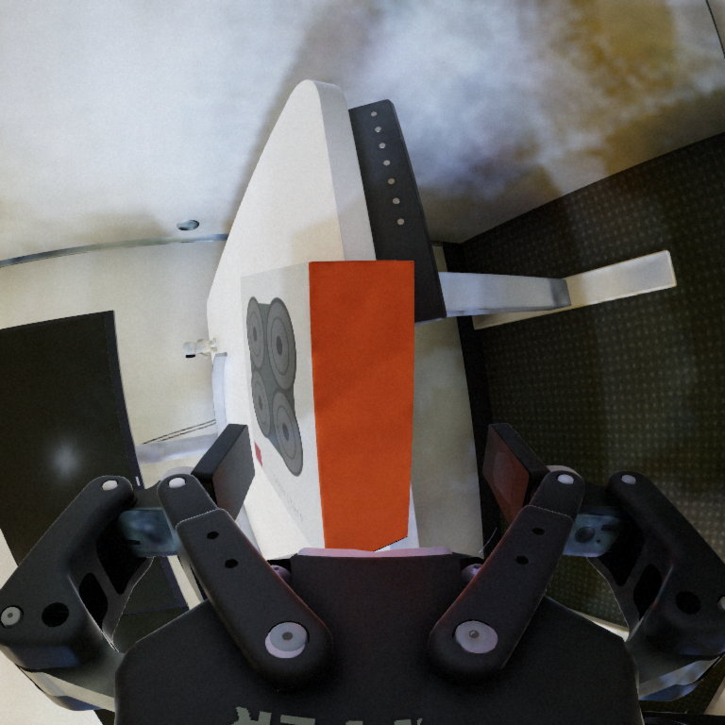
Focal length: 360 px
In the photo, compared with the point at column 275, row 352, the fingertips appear lower.
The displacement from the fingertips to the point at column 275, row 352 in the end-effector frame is 0.040 metres left, 0.030 metres up and 0.020 metres forward.
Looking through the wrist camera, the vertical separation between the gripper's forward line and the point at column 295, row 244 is 0.084 metres up.
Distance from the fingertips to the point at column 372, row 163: 0.156 metres.
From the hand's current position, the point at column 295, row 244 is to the left.
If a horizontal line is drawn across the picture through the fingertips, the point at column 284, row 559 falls below it.
